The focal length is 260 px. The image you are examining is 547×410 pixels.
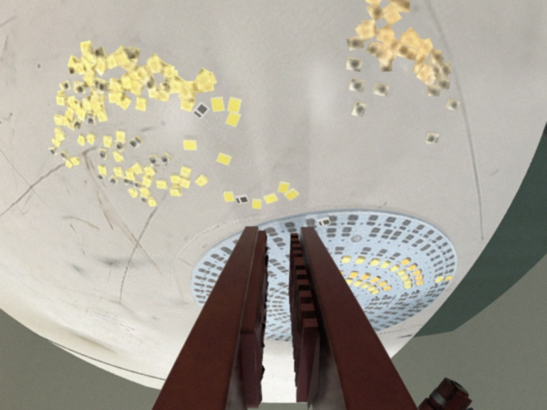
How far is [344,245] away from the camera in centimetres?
9.4

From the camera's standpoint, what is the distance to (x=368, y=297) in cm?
12.4

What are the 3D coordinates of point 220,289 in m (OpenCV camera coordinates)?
(-0.009, 0.014, 0.042)

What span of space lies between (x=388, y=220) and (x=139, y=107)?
0.273 ft

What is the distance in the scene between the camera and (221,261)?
103 mm

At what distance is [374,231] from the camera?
0.288ft

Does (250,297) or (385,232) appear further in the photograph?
(385,232)

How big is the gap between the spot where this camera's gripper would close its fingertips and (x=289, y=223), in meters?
0.014

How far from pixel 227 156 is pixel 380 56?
0.046 m

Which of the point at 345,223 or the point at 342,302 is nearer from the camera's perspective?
the point at 342,302

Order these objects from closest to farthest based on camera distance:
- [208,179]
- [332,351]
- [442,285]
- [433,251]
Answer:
[332,351], [208,179], [433,251], [442,285]

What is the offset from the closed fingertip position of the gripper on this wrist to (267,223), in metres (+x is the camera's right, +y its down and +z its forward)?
(-0.004, -0.011, 0.008)

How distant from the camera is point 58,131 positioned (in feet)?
0.202

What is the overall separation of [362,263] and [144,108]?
0.311 ft

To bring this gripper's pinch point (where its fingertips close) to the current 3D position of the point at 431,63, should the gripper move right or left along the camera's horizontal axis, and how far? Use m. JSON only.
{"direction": "right", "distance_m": 0.035}

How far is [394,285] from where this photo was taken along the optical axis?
116mm

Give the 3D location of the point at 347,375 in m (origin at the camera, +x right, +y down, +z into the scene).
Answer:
(0.008, 0.019, 0.024)

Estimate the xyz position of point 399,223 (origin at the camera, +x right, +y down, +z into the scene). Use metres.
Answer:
(0.044, 0.007, 0.085)

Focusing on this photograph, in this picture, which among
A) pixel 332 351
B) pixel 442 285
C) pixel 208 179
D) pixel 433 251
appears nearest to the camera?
pixel 332 351

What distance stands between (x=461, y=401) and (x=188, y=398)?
0.543 m

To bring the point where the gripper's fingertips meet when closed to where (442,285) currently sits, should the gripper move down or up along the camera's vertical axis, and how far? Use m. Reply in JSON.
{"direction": "down", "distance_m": 0.027}

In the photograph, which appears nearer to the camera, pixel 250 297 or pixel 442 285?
pixel 250 297

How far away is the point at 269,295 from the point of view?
0.122m

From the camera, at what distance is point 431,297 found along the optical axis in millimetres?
128

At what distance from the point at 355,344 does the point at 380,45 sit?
57 mm

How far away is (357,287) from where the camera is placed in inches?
4.58

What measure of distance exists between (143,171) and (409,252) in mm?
102
